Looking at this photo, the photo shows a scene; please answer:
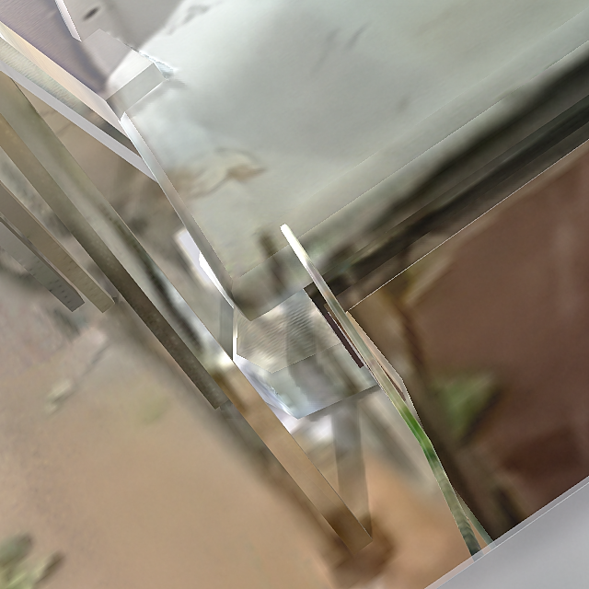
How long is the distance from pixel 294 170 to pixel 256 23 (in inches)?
4.16

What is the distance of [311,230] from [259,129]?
0.274 ft

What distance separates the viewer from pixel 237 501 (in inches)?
71.94

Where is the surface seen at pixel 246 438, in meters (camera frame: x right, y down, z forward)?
(-0.051, 0.151, 1.901)

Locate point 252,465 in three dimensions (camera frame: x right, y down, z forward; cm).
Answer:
(-4.3, 17.5, 186.0)

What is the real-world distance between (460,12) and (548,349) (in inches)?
7.28

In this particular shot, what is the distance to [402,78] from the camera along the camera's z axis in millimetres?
580

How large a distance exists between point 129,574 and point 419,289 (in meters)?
1.388

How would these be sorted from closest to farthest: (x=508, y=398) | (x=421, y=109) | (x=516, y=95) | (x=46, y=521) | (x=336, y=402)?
(x=508, y=398)
(x=516, y=95)
(x=421, y=109)
(x=336, y=402)
(x=46, y=521)

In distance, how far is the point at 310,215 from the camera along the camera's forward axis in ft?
1.762

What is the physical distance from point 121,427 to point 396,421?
0.396 meters

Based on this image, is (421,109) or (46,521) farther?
(46,521)

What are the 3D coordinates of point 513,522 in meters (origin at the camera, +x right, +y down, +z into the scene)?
(0.048, 0.050, 0.401)

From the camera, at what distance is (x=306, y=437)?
184.5 cm

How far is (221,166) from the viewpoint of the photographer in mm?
585

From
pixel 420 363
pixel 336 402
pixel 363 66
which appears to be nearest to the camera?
pixel 420 363

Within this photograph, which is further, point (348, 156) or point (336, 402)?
point (336, 402)

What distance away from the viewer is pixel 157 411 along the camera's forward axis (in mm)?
2032

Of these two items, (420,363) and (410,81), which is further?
(410,81)

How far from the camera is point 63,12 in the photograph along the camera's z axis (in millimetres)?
747

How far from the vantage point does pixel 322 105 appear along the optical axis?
0.594 m

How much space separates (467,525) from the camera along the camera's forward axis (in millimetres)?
398

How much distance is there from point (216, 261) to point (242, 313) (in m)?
0.019
